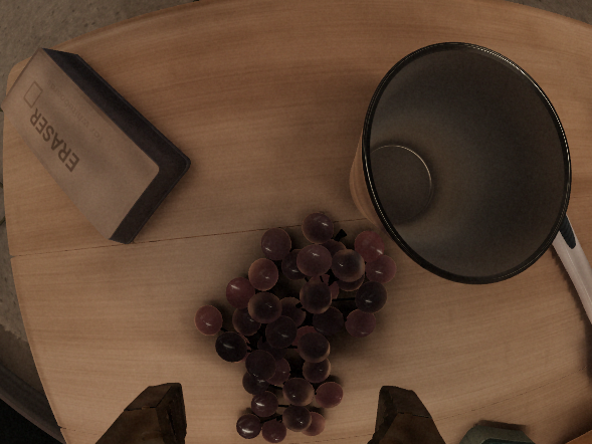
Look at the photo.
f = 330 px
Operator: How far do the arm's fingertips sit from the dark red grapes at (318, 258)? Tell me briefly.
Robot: approx 2.8in
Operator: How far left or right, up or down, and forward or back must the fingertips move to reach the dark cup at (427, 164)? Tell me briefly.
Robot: Head 3.2in to the right, 4.6in up and 1.4in forward.
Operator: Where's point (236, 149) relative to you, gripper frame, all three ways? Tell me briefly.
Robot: 1.0in to the left, 4.9in up and 1.6in forward from the fingertips.
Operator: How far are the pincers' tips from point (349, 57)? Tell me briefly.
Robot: Around 7.4in to point (349, 57).
